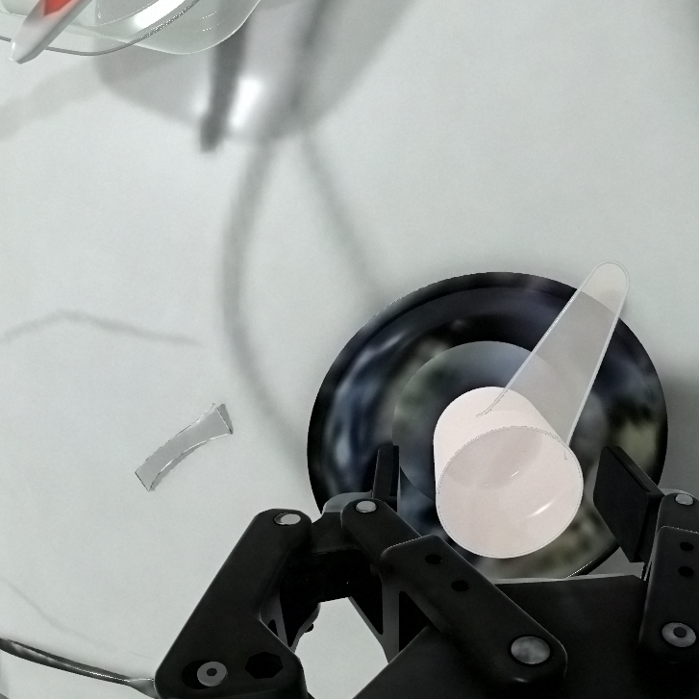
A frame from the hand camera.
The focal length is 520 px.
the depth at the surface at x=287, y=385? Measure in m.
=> Somewhere near 0.203 m.
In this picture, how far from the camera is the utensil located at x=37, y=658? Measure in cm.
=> 26.0 cm from the camera.
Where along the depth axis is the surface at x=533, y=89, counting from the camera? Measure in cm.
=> Looks like 16.7 cm.
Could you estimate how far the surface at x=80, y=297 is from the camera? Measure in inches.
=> About 8.0 in from the camera.
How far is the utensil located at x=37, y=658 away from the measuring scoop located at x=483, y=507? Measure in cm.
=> Looks like 31.1 cm.
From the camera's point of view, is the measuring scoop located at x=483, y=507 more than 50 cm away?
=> Nope
